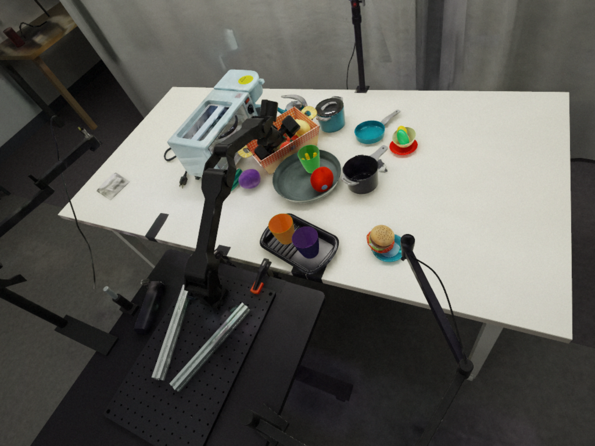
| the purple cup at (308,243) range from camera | 1.12 meters |
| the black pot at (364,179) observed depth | 1.14 meters |
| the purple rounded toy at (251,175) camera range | 1.31 meters |
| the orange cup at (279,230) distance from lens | 1.17 meters |
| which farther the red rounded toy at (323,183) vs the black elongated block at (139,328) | The red rounded toy |
